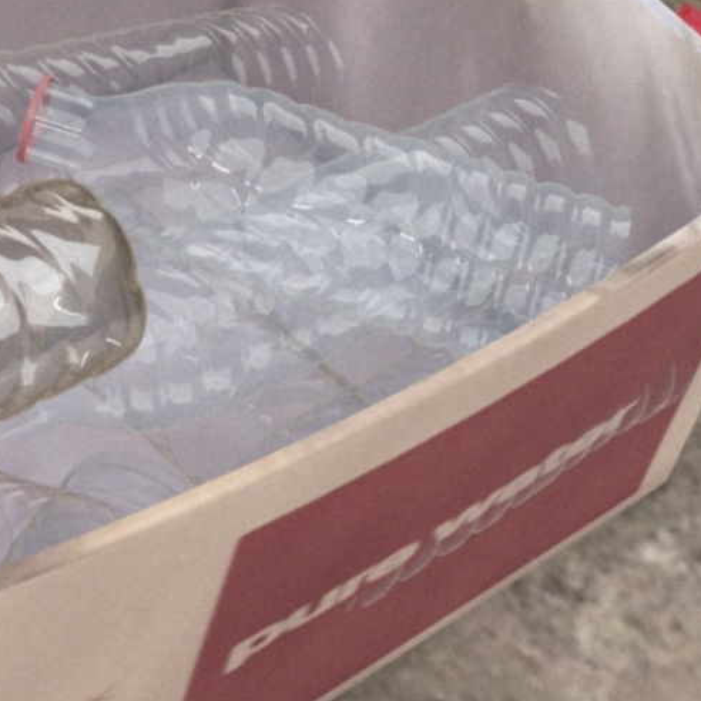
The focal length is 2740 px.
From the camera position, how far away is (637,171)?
0.958 m

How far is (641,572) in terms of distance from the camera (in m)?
0.989

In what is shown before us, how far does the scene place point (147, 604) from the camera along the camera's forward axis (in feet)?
2.488

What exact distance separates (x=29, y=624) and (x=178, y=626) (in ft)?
0.222

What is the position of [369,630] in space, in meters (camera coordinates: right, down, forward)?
(0.006, 0.091, 0.897)

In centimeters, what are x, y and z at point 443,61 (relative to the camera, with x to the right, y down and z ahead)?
(3.5, -10.7, 101.2)

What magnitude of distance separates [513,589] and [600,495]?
0.149 feet

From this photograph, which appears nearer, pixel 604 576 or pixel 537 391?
pixel 537 391

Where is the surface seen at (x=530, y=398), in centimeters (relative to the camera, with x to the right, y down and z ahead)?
(5.5, 1.5, 84.1)

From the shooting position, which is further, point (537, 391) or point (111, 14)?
point (111, 14)

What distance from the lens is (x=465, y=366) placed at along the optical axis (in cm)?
79.0

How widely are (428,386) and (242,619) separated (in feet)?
0.301

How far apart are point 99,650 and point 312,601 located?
99 millimetres

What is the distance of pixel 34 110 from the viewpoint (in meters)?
0.870

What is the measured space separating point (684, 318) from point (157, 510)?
0.240 m

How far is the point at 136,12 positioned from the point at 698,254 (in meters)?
0.287

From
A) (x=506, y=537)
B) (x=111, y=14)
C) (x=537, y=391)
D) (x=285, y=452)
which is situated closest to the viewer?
(x=285, y=452)

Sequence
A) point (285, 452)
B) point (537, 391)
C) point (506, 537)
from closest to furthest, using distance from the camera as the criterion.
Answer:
point (285, 452) < point (537, 391) < point (506, 537)

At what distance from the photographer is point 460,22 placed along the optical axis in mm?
997

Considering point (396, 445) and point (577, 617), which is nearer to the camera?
point (396, 445)

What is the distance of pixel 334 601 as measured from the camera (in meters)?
0.852

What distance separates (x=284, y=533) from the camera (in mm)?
783

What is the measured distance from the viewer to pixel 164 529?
0.732m
